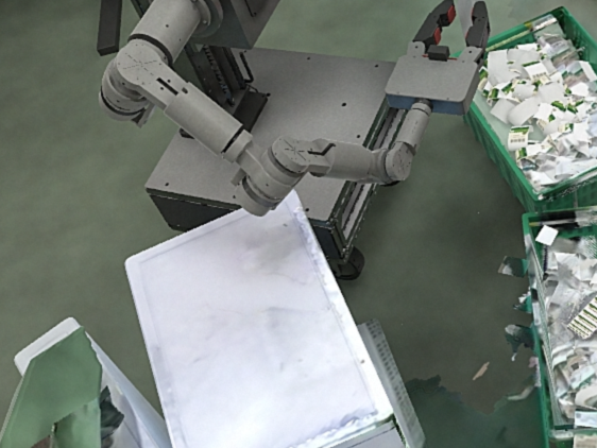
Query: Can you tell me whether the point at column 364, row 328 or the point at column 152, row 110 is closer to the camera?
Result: It's the point at column 152, row 110.
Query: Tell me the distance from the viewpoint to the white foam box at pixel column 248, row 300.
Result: 186 centimetres, roughly.
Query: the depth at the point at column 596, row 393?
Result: The point at column 596, row 393 sits about 200 centimetres away.
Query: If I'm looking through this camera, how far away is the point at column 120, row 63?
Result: 167 centimetres, roughly.
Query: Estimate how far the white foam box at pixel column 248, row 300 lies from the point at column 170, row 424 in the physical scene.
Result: Roughly 28 centimetres in a straight line.
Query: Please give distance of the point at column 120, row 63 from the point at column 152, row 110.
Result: 13 centimetres
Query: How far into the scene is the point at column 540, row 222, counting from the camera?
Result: It's 225 centimetres away.
